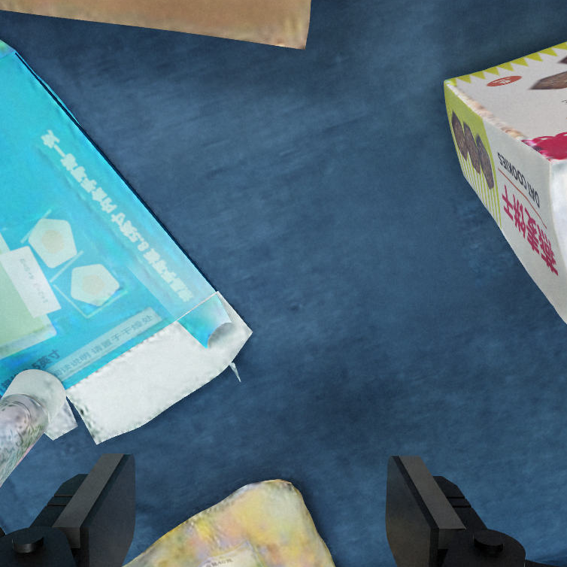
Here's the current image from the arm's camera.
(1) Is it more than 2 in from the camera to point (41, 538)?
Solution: yes
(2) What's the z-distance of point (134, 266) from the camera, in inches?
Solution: 13 in
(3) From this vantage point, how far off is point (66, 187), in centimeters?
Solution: 32 cm
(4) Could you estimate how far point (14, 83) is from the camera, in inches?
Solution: 12 in
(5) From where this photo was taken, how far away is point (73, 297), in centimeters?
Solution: 34 cm
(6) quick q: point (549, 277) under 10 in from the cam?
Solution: yes
